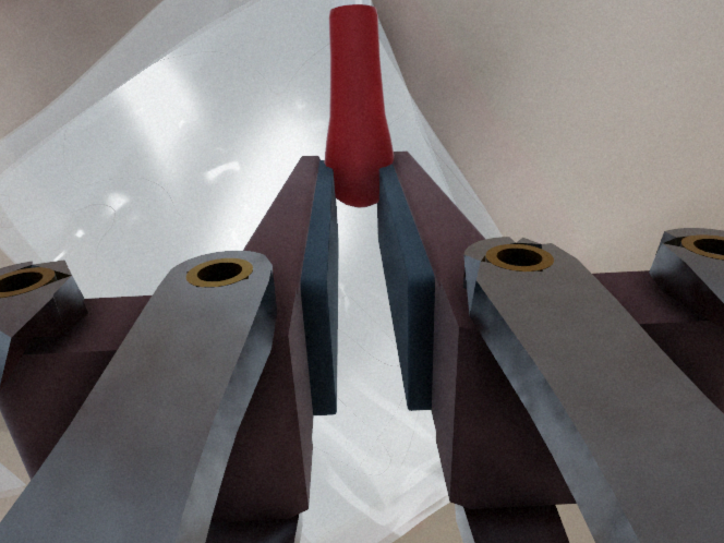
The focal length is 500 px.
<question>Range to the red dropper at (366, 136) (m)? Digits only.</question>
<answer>0.098</answer>
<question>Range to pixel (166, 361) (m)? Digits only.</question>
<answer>0.034</answer>
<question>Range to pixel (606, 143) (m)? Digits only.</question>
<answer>0.129</answer>
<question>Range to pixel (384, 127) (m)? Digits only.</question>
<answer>0.100</answer>
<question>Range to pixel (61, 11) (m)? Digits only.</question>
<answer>0.116</answer>
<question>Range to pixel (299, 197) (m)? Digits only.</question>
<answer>0.082</answer>
